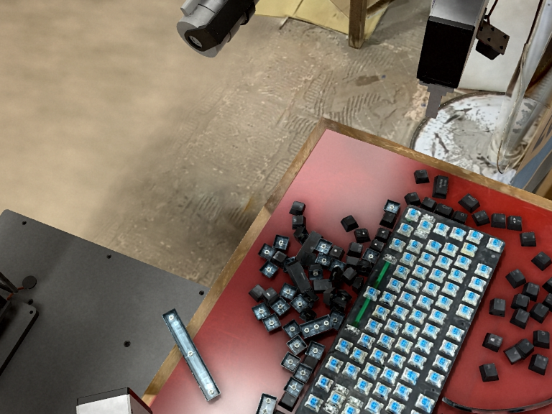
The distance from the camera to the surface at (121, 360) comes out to 1.141 m.
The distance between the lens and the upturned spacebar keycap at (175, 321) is 0.752 m.
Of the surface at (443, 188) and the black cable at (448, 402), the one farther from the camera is the surface at (443, 188).
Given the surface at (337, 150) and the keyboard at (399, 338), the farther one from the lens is the surface at (337, 150).
